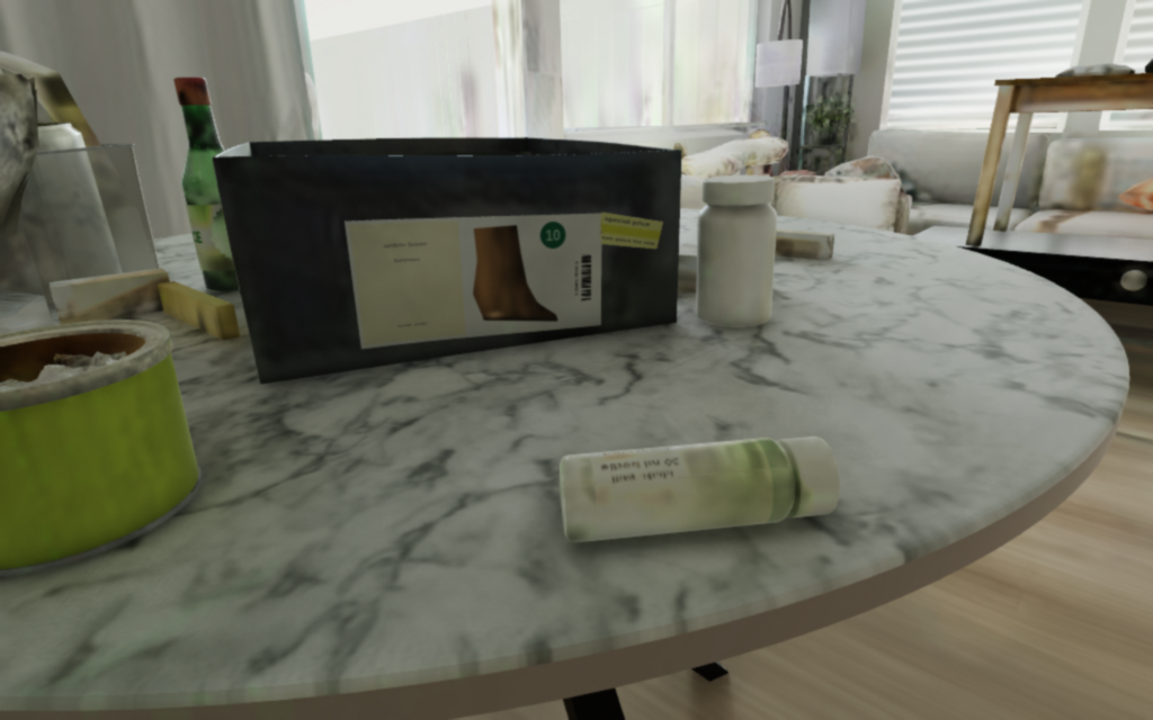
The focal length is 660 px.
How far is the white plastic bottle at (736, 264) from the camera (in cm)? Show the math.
Real size: about 7.9 cm
Edge pixels: (735, 327), (737, 205)
Apparent size = sqrt((737 - 735)^2 + (327 - 205)^2) = 122 px
Distance from the camera = focal length * real size / apparent size = 660 * 7.9 / 122 = 42.7 cm
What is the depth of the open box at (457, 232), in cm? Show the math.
Real size: about 26.6 cm
Edge pixels: (234, 266), (679, 200)
Apparent size = sqrt((679 - 234)^2 + (266 - 200)^2) = 450 px
Distance from the camera = focal length * real size / apparent size = 660 * 26.6 / 450 = 39.0 cm
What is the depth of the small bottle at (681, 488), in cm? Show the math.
Real size: about 9.2 cm
Edge pixels: (560, 499), (838, 474)
Apparent size = sqrt((838 - 560)^2 + (499 - 474)^2) = 279 px
Distance from the camera = focal length * real size / apparent size = 660 * 9.2 / 279 = 21.8 cm
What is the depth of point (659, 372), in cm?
37.2
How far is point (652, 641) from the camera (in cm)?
18.6
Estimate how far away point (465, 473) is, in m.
0.270
